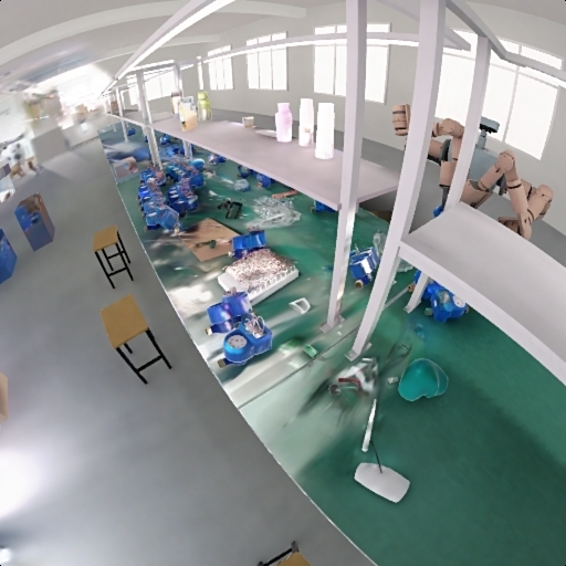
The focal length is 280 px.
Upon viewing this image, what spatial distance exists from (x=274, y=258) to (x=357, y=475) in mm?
871

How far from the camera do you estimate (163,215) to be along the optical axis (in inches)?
55.43

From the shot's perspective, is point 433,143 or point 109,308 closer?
point 433,143

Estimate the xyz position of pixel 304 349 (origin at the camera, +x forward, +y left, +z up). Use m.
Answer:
(0.886, -0.071, -0.220)

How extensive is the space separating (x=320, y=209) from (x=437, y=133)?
78.4 cm

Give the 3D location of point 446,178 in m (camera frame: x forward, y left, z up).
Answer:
(0.874, -0.624, 0.400)

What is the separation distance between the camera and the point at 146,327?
135.1 centimetres

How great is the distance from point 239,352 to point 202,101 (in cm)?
175.7

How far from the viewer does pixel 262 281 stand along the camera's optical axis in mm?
1049

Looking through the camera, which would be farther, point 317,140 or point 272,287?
point 272,287

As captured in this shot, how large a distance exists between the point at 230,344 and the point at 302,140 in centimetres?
84.8

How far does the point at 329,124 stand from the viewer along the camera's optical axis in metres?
0.833

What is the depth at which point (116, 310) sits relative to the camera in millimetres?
1440

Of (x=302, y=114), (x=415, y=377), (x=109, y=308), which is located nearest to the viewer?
(x=415, y=377)

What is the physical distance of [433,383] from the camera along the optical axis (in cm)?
68.8

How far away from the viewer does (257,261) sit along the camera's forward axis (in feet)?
3.765

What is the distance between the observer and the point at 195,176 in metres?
1.796

